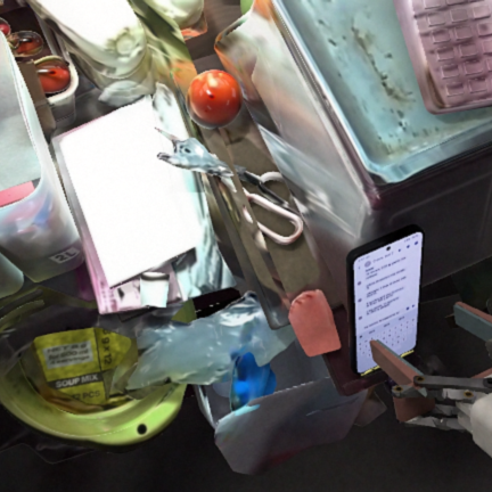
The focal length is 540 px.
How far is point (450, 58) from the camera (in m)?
0.425
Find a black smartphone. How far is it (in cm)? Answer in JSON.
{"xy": [391, 261], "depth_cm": 47.4}
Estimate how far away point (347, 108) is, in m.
0.436
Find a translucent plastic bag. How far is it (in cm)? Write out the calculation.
Pixel: (161, 362)
Endpoints: (195, 320), (219, 382)
Apparent span = √((219 - 195)² + (382 - 320)²) = 66 px
Physical span ≈ 7.7 cm
Depth = focal length · physical span / apparent span = 540 · 7.7 / 66 = 63.0 cm
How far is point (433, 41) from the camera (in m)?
0.427
